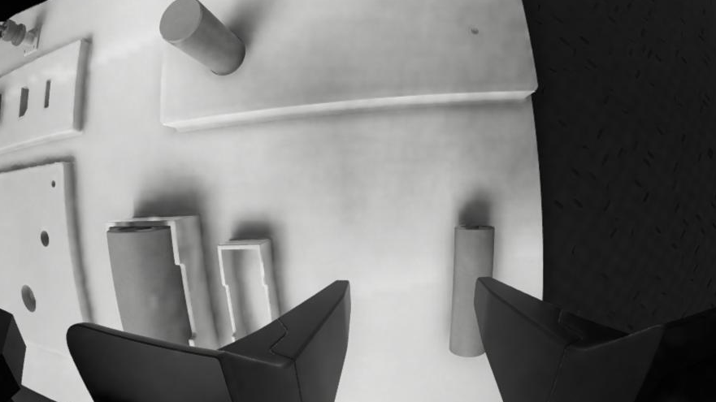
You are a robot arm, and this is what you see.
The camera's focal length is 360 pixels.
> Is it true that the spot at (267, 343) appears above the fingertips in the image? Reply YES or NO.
NO.
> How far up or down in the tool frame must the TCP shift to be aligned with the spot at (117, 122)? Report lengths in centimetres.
Up: 5.5 cm.
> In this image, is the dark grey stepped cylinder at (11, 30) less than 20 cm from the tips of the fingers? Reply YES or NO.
NO.
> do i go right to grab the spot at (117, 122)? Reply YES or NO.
NO.
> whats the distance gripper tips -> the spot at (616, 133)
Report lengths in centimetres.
About 12.1 cm.
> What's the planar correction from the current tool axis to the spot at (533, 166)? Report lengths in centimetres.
Right: 5.1 cm, up: 3.4 cm.
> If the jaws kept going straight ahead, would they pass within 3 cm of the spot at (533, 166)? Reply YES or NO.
NO.
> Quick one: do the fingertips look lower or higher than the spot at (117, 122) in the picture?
Lower.
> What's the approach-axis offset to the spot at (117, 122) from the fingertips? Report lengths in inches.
About 1.7 in.
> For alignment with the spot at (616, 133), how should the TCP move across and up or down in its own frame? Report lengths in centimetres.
Right: 10.0 cm, up: 4.9 cm.
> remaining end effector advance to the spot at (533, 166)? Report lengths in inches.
About 1.5 in.
